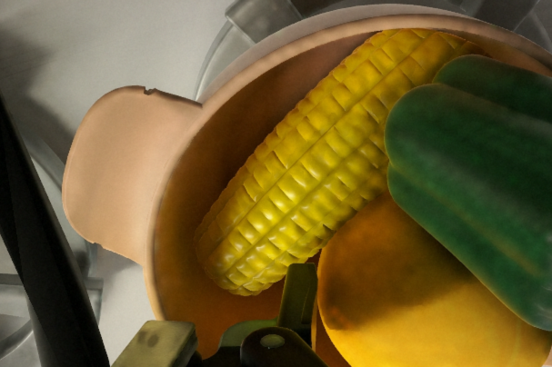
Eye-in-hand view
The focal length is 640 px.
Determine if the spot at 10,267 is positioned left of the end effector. Yes
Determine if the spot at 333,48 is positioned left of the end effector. Yes
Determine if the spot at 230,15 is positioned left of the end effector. Yes
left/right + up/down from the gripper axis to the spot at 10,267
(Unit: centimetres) Go 14.4 centimetres to the left and 1.9 centimetres down.
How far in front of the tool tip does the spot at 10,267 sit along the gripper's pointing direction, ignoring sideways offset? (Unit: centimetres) About 5.7 centimetres.
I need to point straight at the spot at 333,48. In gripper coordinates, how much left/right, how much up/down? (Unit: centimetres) The in-plane displacement from the gripper axis to the spot at 333,48 amounts to 2.7 centimetres to the left and 6.1 centimetres up.
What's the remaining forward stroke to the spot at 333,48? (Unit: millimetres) Estimated 22 millimetres.
